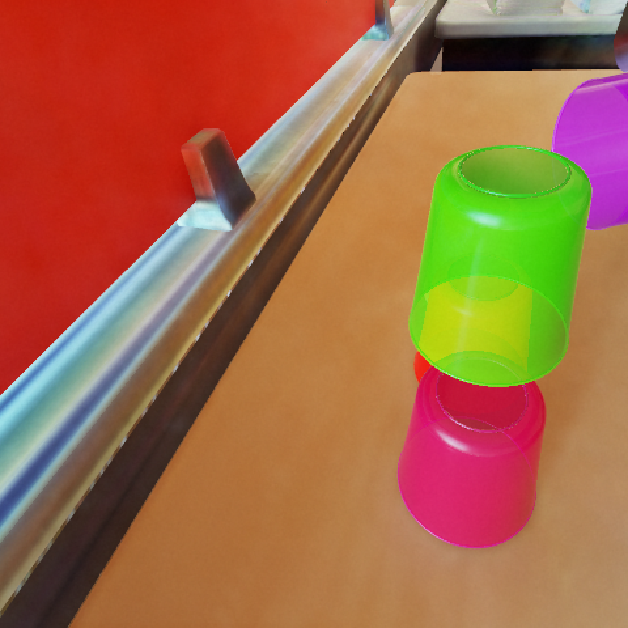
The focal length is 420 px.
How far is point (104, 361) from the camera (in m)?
0.268
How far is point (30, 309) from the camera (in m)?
0.229
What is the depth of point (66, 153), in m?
0.238
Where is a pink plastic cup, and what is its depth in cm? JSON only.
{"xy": [495, 466], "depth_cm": 17.7}
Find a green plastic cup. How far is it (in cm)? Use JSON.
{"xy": [534, 246], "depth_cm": 14.7}
